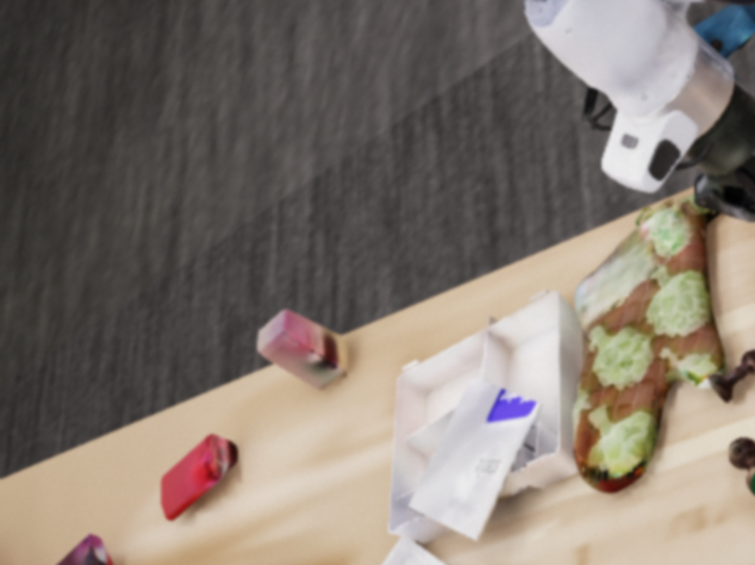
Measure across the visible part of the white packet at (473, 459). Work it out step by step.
True span ~ 14.8 cm
Edges: (442, 523), (507, 391)
Apparent span = sqrt((507 - 442)**2 + (523 - 391)**2) = 147 px
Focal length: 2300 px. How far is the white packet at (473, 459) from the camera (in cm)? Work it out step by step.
Distance from the camera = focal length * true span / apparent span = 2300 * 14.8 / 147 = 231.6 cm
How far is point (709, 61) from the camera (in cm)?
182.0
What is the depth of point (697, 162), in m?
1.847
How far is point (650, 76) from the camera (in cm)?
179.2
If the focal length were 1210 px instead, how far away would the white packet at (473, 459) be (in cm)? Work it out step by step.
Distance from the camera = focal length * true span / apparent span = 1210 * 14.8 / 147 = 121.8 cm
